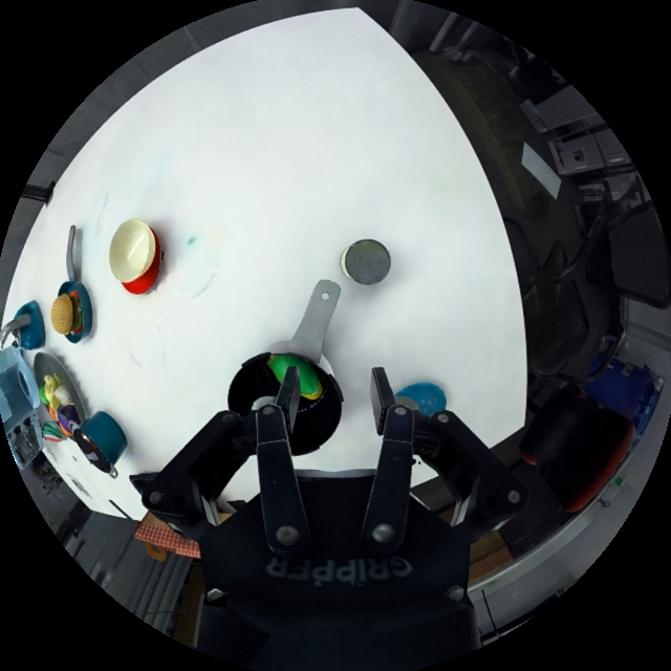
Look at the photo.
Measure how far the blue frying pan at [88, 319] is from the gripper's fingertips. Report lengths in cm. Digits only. 43.4
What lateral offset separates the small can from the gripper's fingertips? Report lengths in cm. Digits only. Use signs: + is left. -3.5
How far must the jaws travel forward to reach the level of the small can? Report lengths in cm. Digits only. 9.6
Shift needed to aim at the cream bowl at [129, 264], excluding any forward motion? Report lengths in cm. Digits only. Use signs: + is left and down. 28.1, -8.0
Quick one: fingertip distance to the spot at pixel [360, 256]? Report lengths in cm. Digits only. 11.8
